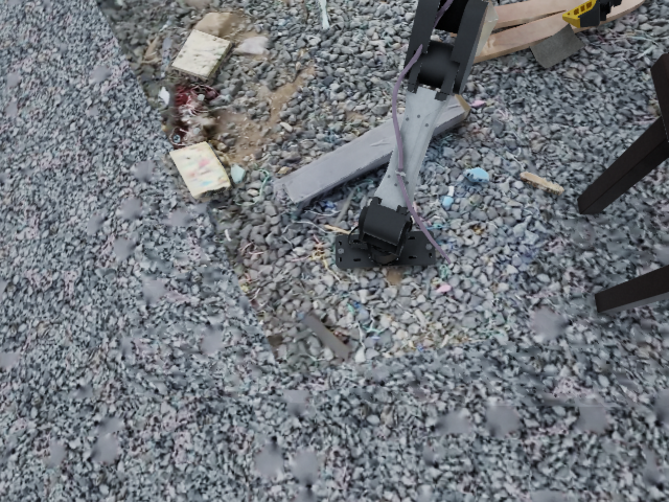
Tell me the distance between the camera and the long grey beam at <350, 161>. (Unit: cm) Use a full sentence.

Judging by eye, the long grey beam at <350, 161> is 87.0 cm from the camera.

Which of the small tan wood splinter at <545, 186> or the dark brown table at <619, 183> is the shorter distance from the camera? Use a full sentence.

In the depth comparison of the small tan wood splinter at <545, 186> and the dark brown table at <619, 183>, the closer one is the dark brown table.

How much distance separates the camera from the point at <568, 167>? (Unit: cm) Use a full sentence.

Judging by eye, the point at <568, 167> is 82.5 cm from the camera.

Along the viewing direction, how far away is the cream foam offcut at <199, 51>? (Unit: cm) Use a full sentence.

Judging by eye, the cream foam offcut at <199, 51> is 105.0 cm from the camera.

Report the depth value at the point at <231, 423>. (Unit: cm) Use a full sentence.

The point at <231, 423> appears at a camera distance of 79.7 cm.

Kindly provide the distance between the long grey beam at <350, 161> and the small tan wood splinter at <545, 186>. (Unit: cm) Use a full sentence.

The Euclidean distance from the long grey beam at <350, 161> to the small tan wood splinter at <545, 186> measures 39.4 cm.

